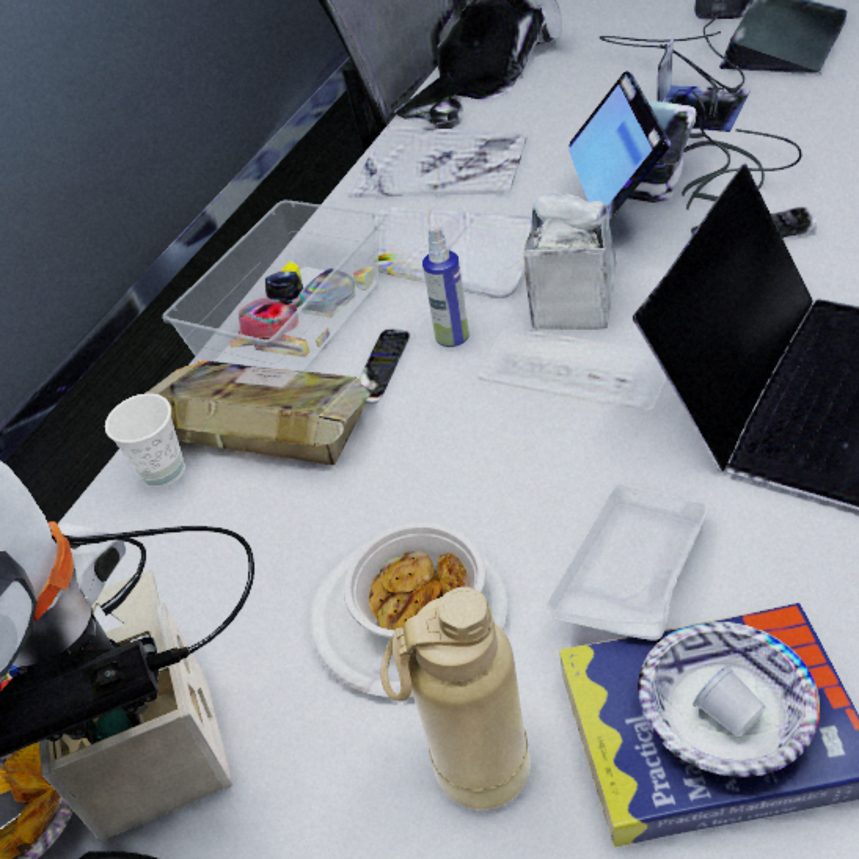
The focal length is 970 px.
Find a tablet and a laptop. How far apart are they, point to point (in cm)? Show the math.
Tablet: at (647, 168), depth ≈ 137.5 cm
Laptop: at (726, 310), depth ≈ 118.5 cm
Difference across the image ≈ 22.9 cm
Depth difference = 137.5 - 118.5 = 19.0 cm
Distance = √(difference across the image² + depth difference²) = √(22.9² + 19.0²) = 29.8 cm
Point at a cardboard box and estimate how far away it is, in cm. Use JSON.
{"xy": [281, 399], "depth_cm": 127.7}
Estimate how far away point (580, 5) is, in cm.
221.2
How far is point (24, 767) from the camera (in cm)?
100.3
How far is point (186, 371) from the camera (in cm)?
139.2
